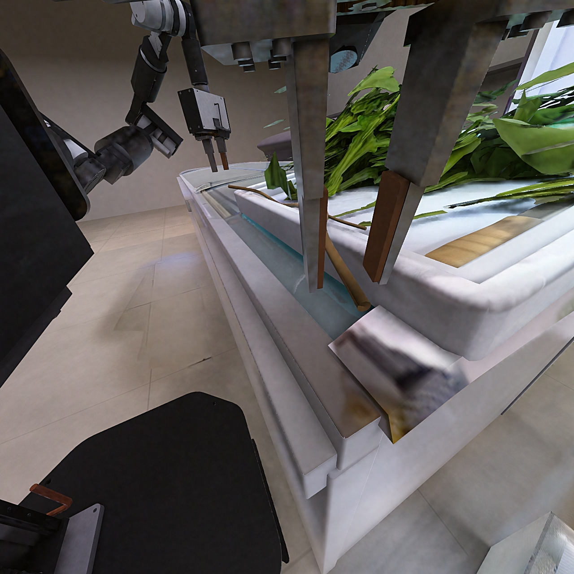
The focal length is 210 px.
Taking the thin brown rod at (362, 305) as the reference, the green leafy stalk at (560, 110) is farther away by 272 mm.
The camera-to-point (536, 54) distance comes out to 956 mm.
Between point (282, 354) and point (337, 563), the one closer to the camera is point (282, 354).
